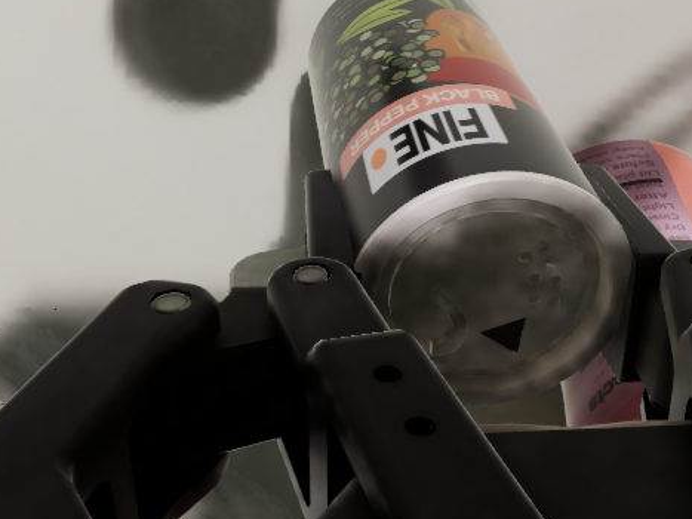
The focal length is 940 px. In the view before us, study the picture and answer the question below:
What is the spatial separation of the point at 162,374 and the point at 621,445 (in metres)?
0.051

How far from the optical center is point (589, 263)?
13.9 cm

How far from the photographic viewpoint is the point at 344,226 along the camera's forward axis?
0.143 m

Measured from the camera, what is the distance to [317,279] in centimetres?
12.2

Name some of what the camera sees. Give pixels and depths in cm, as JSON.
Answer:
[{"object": "pepper shaker", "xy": [405, 104], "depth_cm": 14.9}]

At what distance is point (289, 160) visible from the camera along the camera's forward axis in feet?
0.868

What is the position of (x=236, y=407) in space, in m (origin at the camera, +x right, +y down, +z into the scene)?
(-0.014, 0.019, 0.122)

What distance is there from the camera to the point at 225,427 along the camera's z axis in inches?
4.82

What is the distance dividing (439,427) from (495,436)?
12 millimetres

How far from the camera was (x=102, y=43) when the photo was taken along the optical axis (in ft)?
0.785

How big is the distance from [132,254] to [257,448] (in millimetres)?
91

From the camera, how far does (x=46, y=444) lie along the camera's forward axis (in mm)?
93

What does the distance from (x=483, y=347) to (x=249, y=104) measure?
130 millimetres

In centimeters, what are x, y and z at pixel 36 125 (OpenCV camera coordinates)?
(-8.5, -3.7, 25.1)

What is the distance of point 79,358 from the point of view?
0.106 metres
